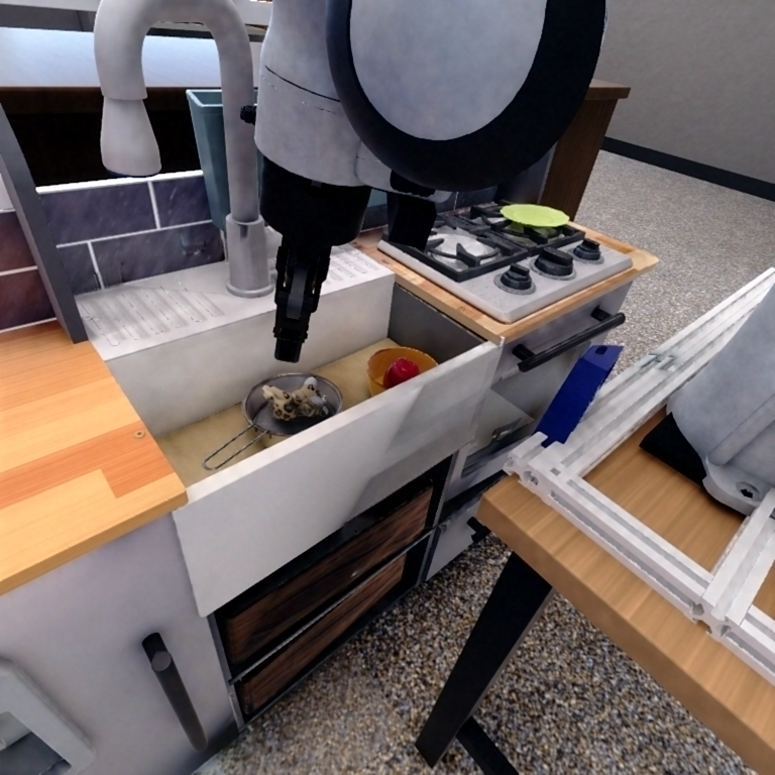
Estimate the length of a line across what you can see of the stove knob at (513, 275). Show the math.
True size ≈ 3.3 cm
Edge pixels: (503, 272), (531, 282)
Size in the image = √((531 - 503)² + (282 - 272)²) = 30 px
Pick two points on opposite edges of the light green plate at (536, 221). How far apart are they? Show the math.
True size ≈ 9.1 cm
Edge pixels: (500, 212), (567, 221)
Size in the image = √((567 - 500)² + (221 - 212)²) = 68 px
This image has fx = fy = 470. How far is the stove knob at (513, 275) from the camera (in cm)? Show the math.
Distance from the camera = focal length × true size / size in the image = 470 × 3.3 / 30 = 51.7 cm
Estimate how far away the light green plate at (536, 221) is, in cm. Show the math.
Distance from the camera = focal length × true size / size in the image = 470 × 9.1 / 68 = 62.9 cm
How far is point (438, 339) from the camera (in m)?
0.545
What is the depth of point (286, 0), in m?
0.239
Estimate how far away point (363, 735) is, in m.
0.651
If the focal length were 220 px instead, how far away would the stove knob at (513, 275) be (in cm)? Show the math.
Distance from the camera = focal length × true size / size in the image = 220 × 3.3 / 30 = 24.2 cm
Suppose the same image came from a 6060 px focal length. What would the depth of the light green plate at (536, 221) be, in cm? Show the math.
Distance from the camera = focal length × true size / size in the image = 6060 × 9.1 / 68 = 811.0 cm
